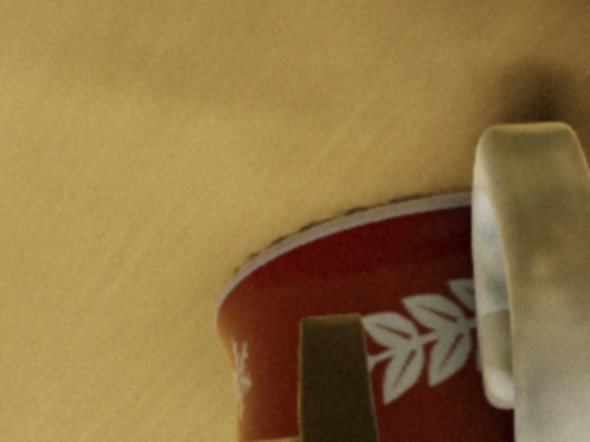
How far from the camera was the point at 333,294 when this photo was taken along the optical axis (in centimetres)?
20.8

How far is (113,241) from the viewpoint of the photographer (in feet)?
0.706

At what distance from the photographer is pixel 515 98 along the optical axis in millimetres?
182

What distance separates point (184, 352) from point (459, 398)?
79 mm

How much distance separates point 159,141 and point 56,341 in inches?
2.99

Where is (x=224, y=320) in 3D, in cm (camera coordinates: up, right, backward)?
(-1.7, -1.2, -23.3)

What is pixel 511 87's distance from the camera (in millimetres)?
179

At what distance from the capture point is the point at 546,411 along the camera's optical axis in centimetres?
15.3

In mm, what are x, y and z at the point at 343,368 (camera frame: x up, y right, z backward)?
(-16, 5, -148)

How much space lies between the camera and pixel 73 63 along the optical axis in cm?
17.0

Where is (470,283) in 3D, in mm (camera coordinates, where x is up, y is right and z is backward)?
(-9, 25, -200)

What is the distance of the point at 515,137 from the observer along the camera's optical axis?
171mm

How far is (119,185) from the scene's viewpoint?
0.199 meters

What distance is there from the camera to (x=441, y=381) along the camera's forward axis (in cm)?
19.5
